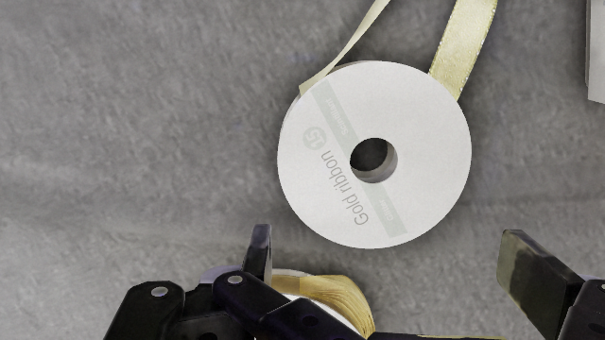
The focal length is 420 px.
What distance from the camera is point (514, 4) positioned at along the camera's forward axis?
0.18 metres

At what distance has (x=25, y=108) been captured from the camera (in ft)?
0.63

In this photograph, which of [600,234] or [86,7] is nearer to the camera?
[86,7]

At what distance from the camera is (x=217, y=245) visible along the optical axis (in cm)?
21.0

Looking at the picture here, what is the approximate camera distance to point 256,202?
204 mm

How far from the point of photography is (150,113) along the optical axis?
0.630 ft

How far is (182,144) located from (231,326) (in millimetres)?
110

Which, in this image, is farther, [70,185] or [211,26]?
[70,185]

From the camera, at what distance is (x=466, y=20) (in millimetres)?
173

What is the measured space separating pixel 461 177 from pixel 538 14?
0.08 metres

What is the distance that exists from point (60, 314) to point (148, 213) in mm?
79

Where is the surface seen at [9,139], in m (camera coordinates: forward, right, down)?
(0.195, -0.137, -0.014)

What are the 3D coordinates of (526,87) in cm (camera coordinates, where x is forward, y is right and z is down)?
(18.9, 10.2, -3.8)

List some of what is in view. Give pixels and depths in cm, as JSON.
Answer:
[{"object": "smaller white ribbon spool", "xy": [320, 185], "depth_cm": 18.1}]

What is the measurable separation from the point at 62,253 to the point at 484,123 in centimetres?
21.6

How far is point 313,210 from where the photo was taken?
0.603ft

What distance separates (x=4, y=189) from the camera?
20.2cm

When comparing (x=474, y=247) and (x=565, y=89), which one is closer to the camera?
(x=565, y=89)
